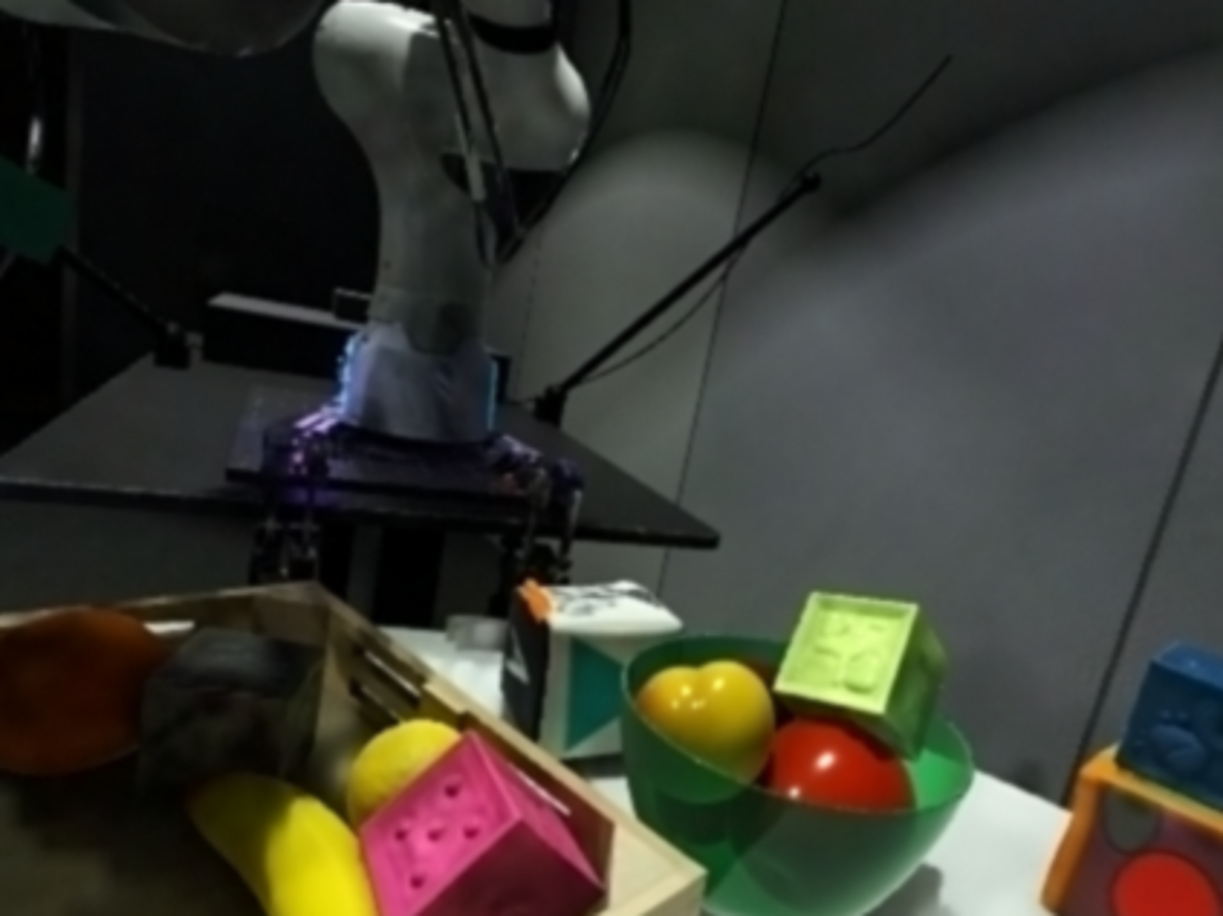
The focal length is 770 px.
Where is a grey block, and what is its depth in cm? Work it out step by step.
Position in the image: (252, 680)
Edges: (141, 707), (315, 732)
Apparent size = √((315 − 141)² + (732 − 707)²) = 176 px
Real size ≈ 7.9 cm
Depth = focal length × real size ÷ apparent size = 770 × 7.9 ÷ 176 = 34.6 cm
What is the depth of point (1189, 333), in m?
1.173
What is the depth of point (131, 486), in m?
0.569
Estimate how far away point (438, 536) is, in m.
0.762
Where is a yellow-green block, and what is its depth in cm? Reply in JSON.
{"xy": [900, 663], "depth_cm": 32.9}
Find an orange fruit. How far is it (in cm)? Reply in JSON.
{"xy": [65, 718], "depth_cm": 29.8}
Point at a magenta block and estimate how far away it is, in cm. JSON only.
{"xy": [481, 859], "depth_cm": 23.6}
